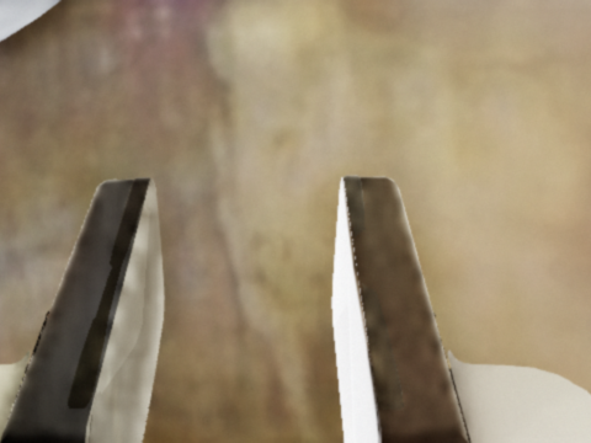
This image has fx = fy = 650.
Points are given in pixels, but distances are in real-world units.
- point-to-point distance the spot at <241, 358>–the spot at <102, 53>: 6.6 cm.
- point-to-point distance the spot at <94, 158>–the spot at <548, 432>: 10.1 cm.
- distance the spot at <253, 256> to the spot at <38, 180>: 4.5 cm.
- the spot at <176, 183> camera distance: 12.6 cm.
- the spot at <548, 432> camera range: 5.0 cm.
